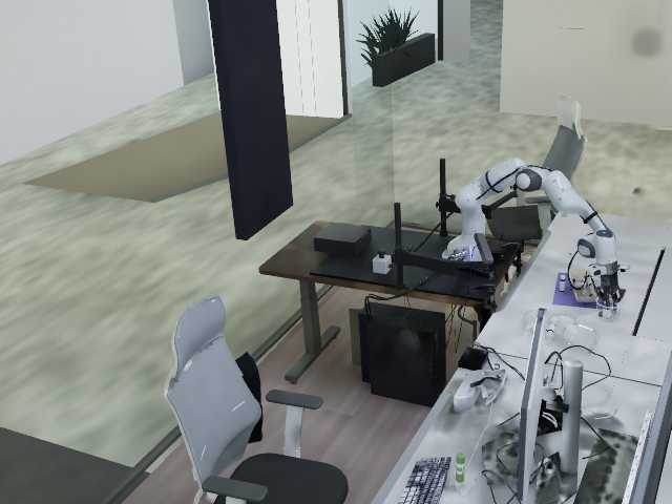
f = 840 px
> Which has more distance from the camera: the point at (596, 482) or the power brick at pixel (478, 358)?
The power brick at pixel (478, 358) is the farther one.
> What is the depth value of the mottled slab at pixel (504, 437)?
Maybe 2.97 meters.
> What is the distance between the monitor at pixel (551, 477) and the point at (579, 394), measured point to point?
Best guess: 0.32 meters.
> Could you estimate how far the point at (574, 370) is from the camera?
Close to 2.61 meters.
